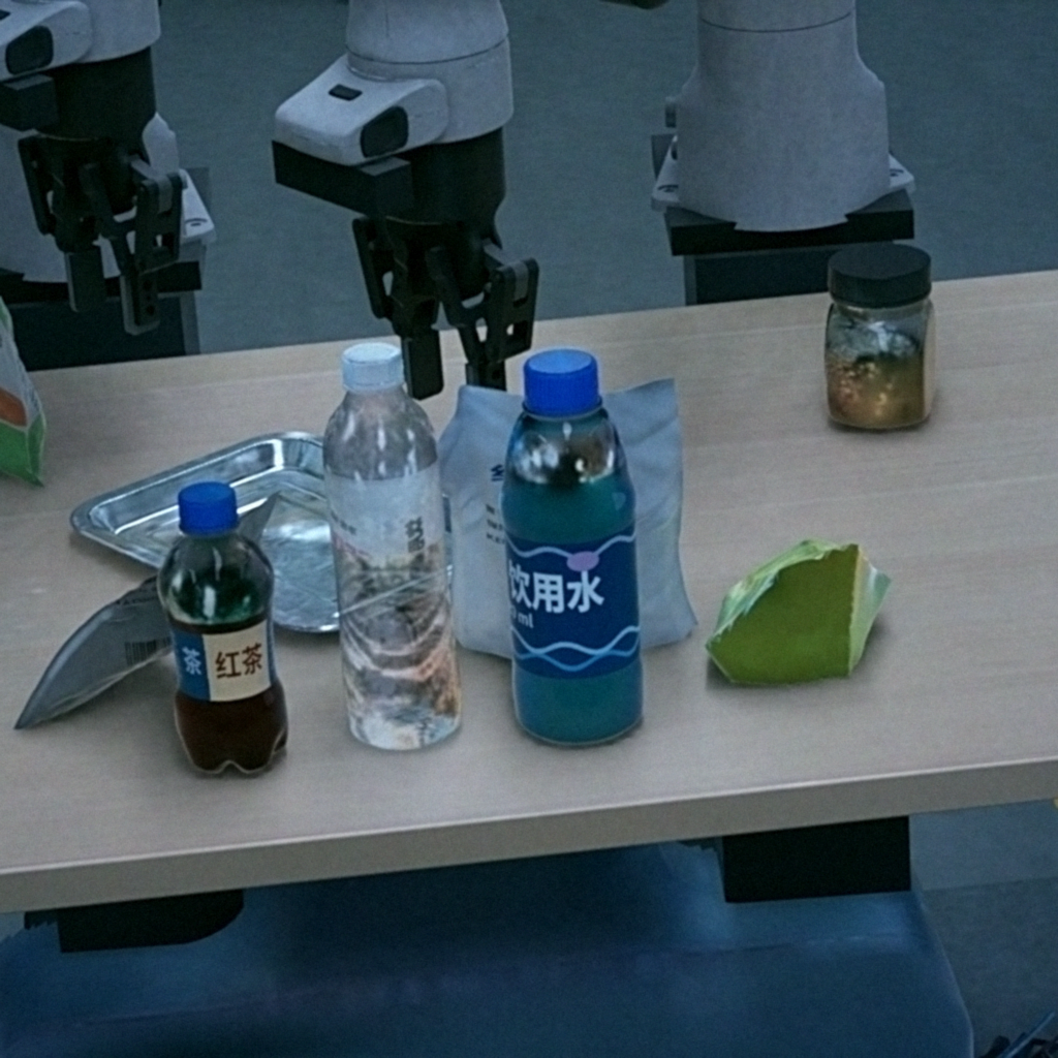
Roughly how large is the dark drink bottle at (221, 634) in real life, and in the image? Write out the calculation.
Real span: about 12.8 cm
Edge pixels: (211, 533), (235, 764)
Span in the image = sqrt((235 - 211)^2 + (764 - 533)^2) = 232 px
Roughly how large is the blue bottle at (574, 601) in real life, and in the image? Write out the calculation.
Real span: about 18.0 cm
Edge pixels: (562, 415), (584, 744)
Span in the image = sqrt((584 - 562)^2 + (744 - 415)^2) = 330 px
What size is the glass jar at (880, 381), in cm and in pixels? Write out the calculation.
Real span: about 7.4 cm
Edge pixels: (880, 309), (880, 427)
Span in the image = 427 - 309 = 118 px
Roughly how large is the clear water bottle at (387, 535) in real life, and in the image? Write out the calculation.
Real span: about 19.8 cm
Edge pixels: (374, 390), (407, 749)
Span in the image = sqrt((407 - 374)^2 + (749 - 390)^2) = 361 px
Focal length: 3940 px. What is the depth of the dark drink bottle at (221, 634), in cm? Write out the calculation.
Depth = focal length * real span / span in the image = 3940 * 12.8 / 232 = 217.4 cm
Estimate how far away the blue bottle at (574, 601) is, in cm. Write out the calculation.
Depth = focal length * real span / span in the image = 3940 * 18.0 / 330 = 214.9 cm
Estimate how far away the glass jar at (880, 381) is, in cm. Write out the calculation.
Depth = focal length * real span / span in the image = 3940 * 7.4 / 118 = 247.1 cm
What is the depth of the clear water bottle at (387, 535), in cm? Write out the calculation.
Depth = focal length * real span / span in the image = 3940 * 19.8 / 361 = 216.1 cm
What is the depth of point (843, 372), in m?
2.42
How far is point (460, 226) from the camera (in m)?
2.16
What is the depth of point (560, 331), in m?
2.64
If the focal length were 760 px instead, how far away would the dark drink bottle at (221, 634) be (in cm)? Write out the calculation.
Depth = focal length * real span / span in the image = 760 * 12.8 / 232 = 41.9 cm
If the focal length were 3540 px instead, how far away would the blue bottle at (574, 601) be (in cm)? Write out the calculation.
Depth = focal length * real span / span in the image = 3540 * 18.0 / 330 = 193.1 cm
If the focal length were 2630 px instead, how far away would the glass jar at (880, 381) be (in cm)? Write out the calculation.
Depth = focal length * real span / span in the image = 2630 * 7.4 / 118 = 164.9 cm
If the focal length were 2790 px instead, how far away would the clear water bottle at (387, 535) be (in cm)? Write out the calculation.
Depth = focal length * real span / span in the image = 2790 * 19.8 / 361 = 153.0 cm
